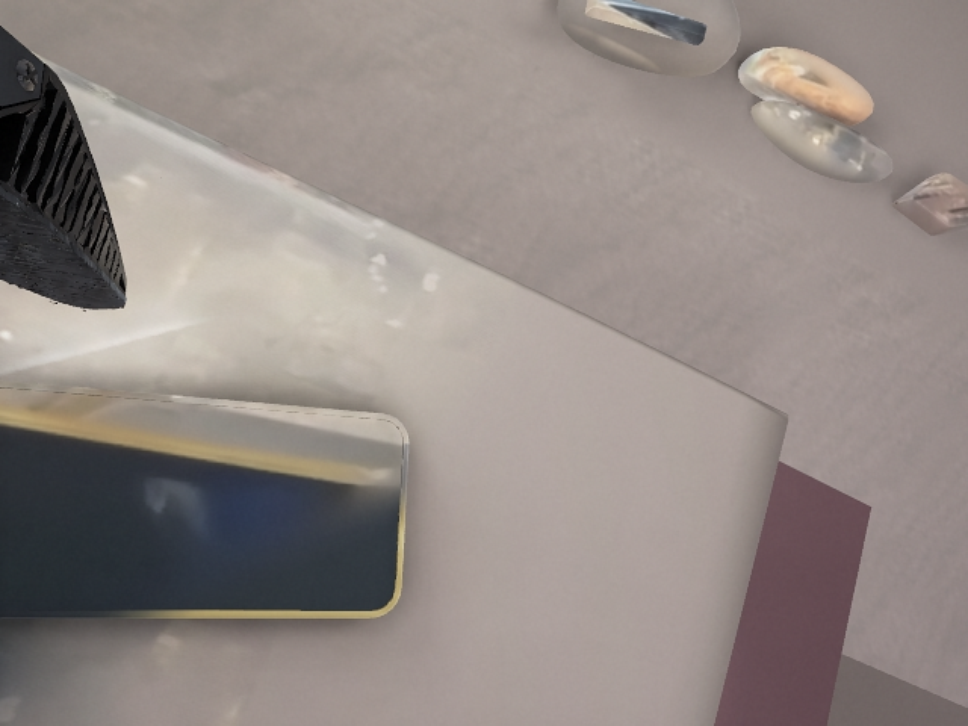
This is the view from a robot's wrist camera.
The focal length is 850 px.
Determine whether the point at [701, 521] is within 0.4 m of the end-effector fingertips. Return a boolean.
True
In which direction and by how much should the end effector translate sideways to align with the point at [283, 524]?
Close to 0.002 m to the right.
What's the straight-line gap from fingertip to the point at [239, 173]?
About 0.168 m from the point at [239, 173].
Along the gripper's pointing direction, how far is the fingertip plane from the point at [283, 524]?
About 0.103 m.
